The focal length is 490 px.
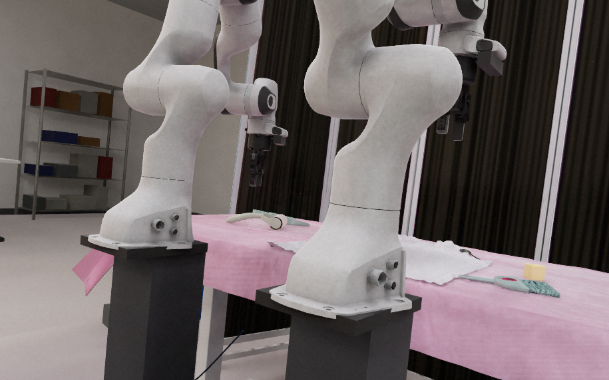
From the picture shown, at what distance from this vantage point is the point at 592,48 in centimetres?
159.9

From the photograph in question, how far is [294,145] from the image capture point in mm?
2255

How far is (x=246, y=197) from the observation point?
2.12 metres

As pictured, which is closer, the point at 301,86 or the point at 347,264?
the point at 347,264

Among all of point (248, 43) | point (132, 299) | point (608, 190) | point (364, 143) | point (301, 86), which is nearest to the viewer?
point (364, 143)

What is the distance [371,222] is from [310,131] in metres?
1.64

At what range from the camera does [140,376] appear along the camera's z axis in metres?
0.99

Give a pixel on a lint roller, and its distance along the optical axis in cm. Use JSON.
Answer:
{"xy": [271, 220], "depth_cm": 154.9}

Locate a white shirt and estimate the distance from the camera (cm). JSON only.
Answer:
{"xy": [420, 264], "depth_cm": 116.5}

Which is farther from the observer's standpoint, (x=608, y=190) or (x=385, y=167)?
(x=608, y=190)

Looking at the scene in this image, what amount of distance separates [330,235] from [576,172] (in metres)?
1.25

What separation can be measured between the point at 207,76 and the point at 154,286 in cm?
44.2

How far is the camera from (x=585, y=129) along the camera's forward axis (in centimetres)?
160.1

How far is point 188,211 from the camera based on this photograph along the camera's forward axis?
102.9cm

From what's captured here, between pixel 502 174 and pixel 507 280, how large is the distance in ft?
2.76

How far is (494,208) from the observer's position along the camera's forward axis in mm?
1796

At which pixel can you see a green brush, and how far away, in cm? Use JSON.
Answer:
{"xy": [531, 287], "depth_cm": 100.5}

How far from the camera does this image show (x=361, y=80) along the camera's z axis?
2.352 ft

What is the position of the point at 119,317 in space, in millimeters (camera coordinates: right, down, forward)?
(-400, 277, 1040)

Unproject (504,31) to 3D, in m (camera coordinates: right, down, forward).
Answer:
(0.730, -0.579, 1.795)
